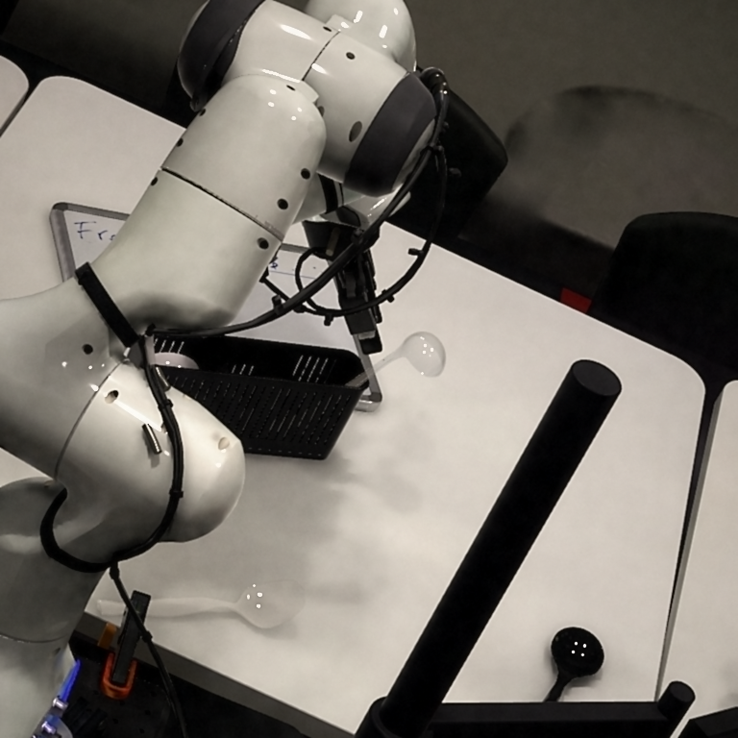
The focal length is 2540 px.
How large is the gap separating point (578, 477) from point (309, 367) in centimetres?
38.2

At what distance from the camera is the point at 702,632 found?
2796mm

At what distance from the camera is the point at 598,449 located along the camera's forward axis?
2995 millimetres

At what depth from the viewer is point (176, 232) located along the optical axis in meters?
1.926

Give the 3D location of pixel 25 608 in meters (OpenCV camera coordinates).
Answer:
(-0.273, 0.190, 2.019)

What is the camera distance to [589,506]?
114.08 inches

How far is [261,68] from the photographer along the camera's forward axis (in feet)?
6.585

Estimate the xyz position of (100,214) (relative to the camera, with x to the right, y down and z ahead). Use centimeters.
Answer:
(-31.1, -17.9, 294.9)

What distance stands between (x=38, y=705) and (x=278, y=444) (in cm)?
70.9

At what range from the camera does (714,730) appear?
184.2cm

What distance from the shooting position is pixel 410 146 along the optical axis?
2023 mm

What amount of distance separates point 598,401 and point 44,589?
2.026 feet

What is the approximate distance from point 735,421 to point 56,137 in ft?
2.964

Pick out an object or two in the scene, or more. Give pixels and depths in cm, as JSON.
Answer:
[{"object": "clear spoon", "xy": [272, 602], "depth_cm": 254.2}, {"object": "black spoon", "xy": [582, 645], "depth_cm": 268.0}]

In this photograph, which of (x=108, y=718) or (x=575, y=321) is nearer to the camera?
(x=108, y=718)

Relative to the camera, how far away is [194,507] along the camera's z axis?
1.921 meters

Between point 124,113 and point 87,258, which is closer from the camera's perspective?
point 87,258

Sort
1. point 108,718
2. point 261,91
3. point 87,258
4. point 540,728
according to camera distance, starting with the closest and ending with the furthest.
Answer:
point 540,728, point 261,91, point 108,718, point 87,258
